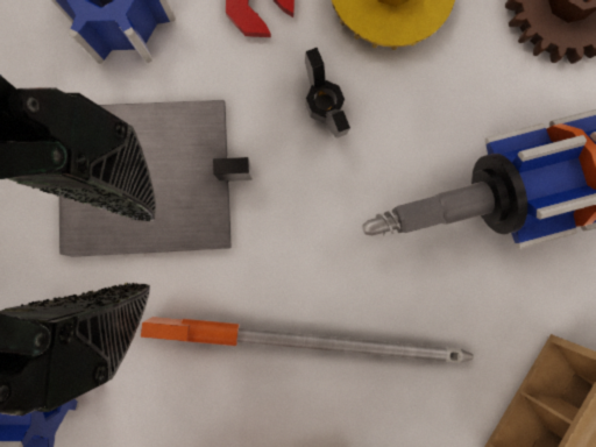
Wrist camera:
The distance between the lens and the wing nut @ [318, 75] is 27 cm.
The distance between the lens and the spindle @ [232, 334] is 26 cm.
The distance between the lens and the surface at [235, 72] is 29 cm.
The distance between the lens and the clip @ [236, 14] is 29 cm.
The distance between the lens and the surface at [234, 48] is 29 cm.
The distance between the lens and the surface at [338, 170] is 29 cm.
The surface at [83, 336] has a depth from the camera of 13 cm.
